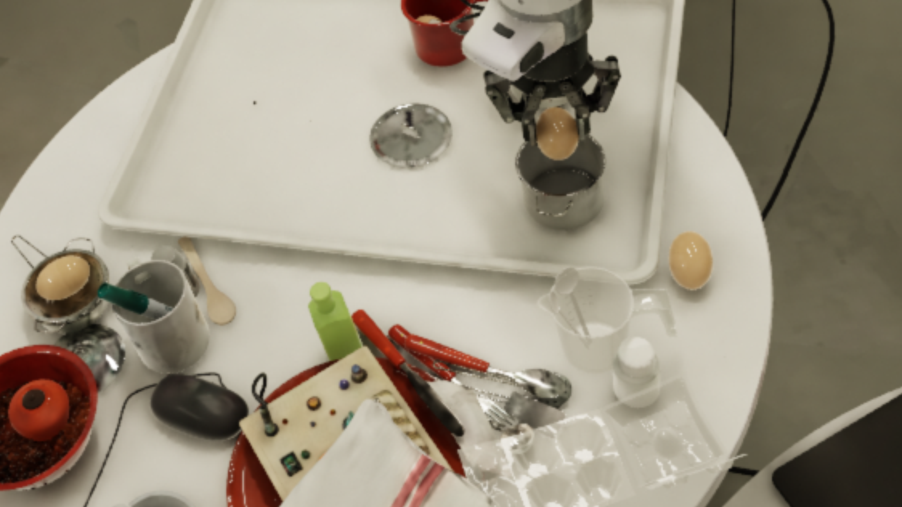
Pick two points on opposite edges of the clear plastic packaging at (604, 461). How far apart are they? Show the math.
True size ≈ 8.9 cm
Edges: (587, 412), (618, 501)
Size in pixels = √((618 − 587)² + (501 − 412)²) = 94 px
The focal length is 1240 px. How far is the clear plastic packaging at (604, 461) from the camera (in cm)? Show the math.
Depth = focal length × true size / size in pixels = 1240 × 8.9 / 94 = 117.4 cm
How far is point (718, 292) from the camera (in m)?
1.285
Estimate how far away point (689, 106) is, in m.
1.458
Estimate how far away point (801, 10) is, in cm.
249.8
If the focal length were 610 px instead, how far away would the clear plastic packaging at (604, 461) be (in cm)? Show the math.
Depth = focal length × true size / size in pixels = 610 × 8.9 / 94 = 57.8 cm
